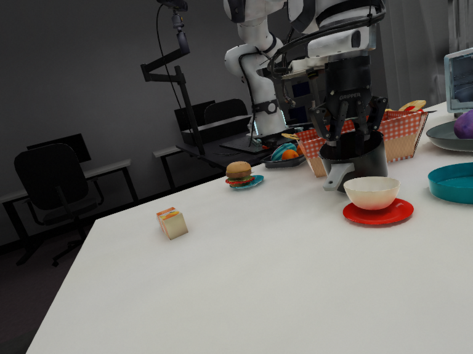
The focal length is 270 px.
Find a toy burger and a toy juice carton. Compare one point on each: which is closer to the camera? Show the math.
Toy burger: at (239, 179), depth ≈ 72.1 cm
Toy juice carton: at (177, 223), depth ≈ 51.7 cm
Comparison: 51.7 < 72.1
Closer to the camera: toy juice carton
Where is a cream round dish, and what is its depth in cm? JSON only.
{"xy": [368, 194], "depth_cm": 38.6}
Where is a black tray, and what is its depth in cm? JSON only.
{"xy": [267, 164], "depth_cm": 85.5}
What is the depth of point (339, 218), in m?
0.427
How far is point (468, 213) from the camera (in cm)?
35.0
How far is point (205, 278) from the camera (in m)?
0.363
